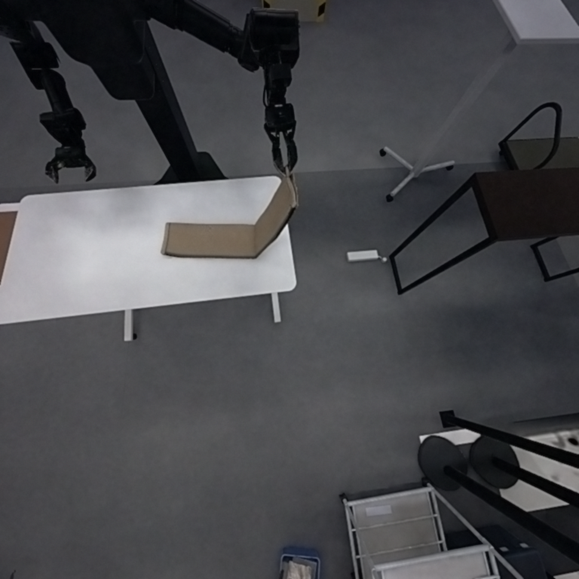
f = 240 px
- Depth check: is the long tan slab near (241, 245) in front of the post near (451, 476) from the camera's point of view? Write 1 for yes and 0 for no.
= 1
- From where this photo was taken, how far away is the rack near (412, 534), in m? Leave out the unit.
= 1.38
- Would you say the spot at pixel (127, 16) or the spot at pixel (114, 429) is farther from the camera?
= spot at pixel (114, 429)
